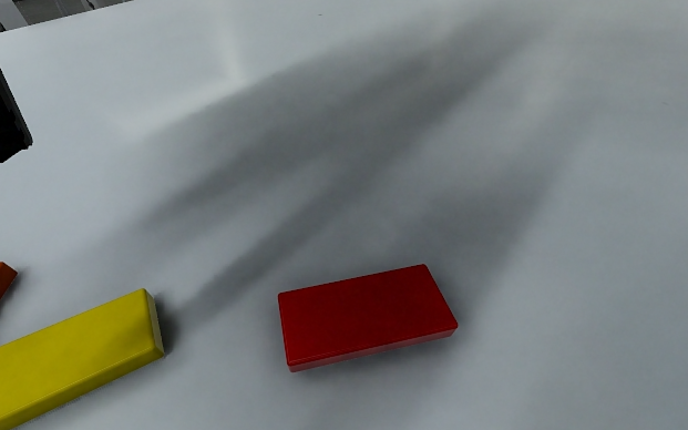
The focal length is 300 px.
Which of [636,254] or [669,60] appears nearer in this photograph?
[636,254]

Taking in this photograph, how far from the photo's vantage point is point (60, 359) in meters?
0.064

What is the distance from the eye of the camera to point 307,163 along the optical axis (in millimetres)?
132

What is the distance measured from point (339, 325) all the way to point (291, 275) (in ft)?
0.082

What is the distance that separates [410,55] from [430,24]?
0.068m

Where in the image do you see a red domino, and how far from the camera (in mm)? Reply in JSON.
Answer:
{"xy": [412, 290], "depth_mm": 82}

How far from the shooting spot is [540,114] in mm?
163

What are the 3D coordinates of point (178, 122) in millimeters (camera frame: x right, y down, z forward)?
(-87, -48, 153)

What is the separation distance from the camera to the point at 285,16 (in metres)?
0.282

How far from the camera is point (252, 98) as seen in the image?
173mm

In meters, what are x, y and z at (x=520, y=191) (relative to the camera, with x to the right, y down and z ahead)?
(0.065, -0.008, 0.123)

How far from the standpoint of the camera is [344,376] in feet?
0.239

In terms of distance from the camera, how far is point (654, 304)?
9.1 cm

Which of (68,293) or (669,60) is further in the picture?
(669,60)

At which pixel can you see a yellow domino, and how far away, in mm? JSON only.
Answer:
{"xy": [116, 349], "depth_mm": 67}

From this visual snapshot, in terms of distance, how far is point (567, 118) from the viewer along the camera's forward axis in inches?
6.34

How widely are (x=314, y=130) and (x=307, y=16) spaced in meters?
0.190

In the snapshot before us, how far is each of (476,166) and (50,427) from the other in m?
0.156

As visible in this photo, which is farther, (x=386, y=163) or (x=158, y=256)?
(x=386, y=163)
